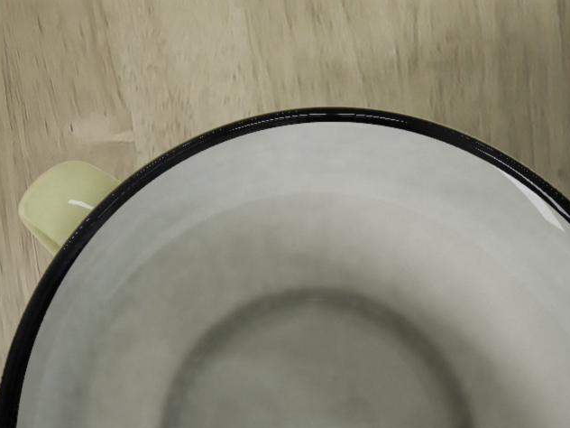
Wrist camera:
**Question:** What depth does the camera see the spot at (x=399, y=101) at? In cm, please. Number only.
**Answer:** 19.7

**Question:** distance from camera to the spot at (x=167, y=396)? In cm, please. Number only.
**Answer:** 14.7

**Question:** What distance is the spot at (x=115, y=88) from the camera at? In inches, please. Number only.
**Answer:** 8.8

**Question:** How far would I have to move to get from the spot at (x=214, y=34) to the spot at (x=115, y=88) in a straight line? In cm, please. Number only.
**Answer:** 4.4

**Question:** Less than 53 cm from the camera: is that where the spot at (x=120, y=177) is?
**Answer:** Yep.

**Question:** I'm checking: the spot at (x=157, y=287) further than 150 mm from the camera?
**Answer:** Nope.

